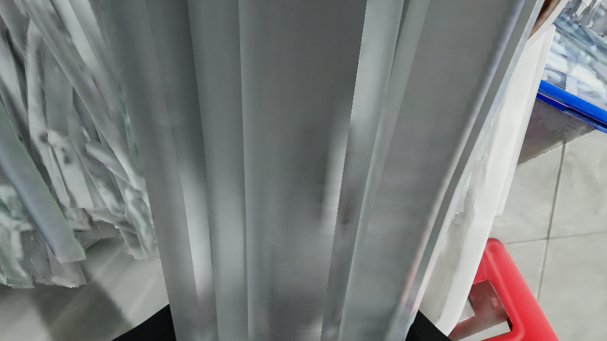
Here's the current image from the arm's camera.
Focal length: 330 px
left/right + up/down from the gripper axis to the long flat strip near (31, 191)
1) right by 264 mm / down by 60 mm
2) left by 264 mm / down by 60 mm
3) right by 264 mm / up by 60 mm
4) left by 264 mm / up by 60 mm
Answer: 2) left by 264 mm / down by 60 mm
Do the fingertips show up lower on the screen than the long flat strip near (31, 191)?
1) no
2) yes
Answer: 2) yes
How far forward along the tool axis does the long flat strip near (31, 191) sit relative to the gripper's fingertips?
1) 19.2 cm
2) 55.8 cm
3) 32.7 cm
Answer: 1) 19.2 cm
